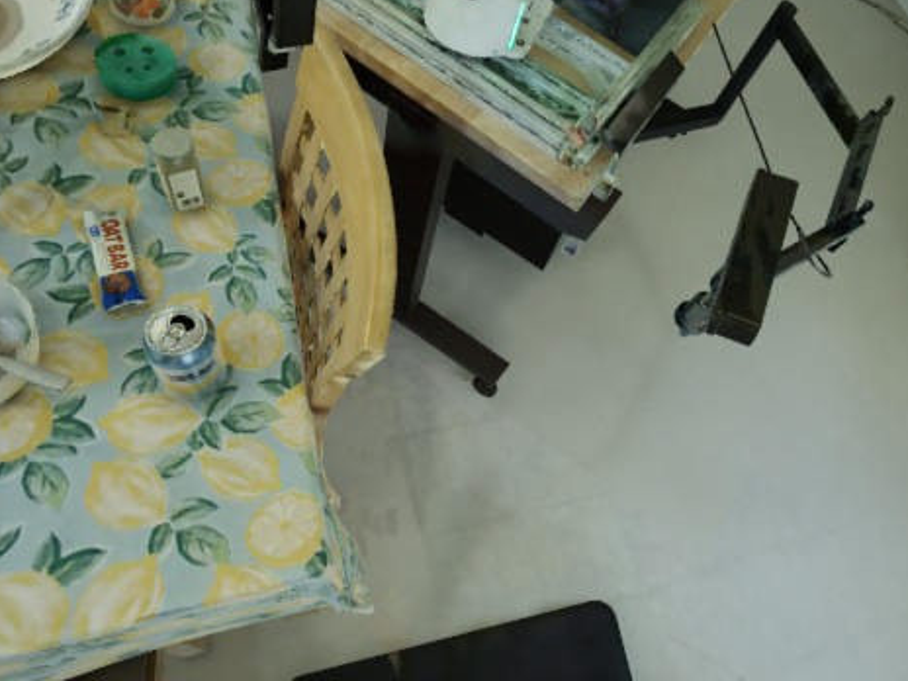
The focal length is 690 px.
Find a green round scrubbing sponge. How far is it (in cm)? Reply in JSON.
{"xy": [149, 57], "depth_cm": 92.6}
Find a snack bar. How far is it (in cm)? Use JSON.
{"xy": [100, 233], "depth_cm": 81.1}
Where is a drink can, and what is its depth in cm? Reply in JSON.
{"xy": [177, 347], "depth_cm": 66.8}
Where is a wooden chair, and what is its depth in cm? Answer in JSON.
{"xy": [327, 92], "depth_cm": 80.8}
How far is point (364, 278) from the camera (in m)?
0.705
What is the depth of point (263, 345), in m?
0.813
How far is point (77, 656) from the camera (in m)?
0.723
